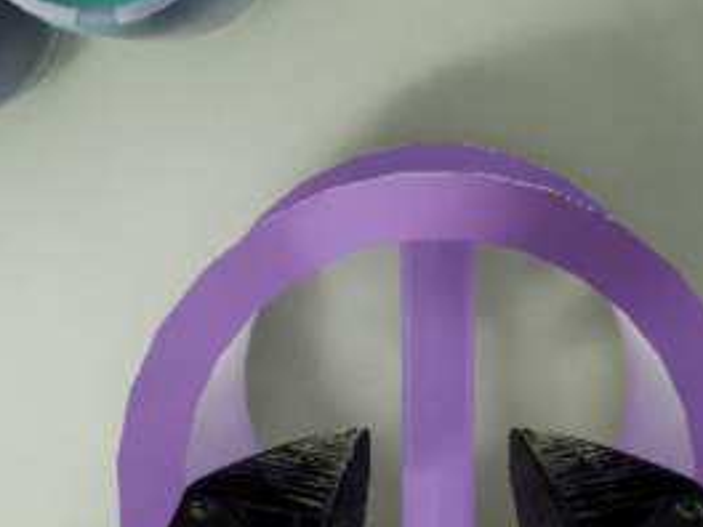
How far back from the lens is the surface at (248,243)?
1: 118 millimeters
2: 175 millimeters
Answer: 2
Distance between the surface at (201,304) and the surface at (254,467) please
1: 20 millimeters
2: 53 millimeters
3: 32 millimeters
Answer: 3
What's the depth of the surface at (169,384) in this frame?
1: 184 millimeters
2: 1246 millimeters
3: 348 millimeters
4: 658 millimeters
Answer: 1
